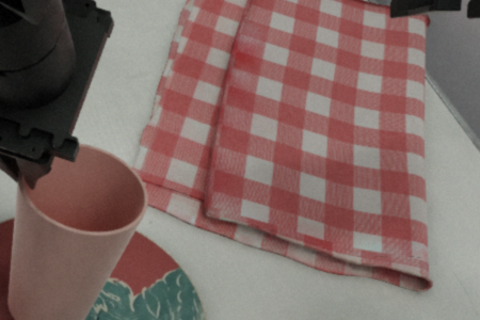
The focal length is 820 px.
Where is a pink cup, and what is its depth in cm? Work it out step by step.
Position in the image: (84, 212)
Endpoints: (12, 315), (105, 151)
Apparent size = sqrt((105 - 12)**2 + (315 - 151)**2) = 189 px
Actual size ~ 13.9 cm
Distance = focal length * actual size / apparent size = 820 * 13.9 / 189 = 60.3 cm
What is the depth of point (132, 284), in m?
0.69
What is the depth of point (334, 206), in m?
0.81
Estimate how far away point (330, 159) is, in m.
0.85
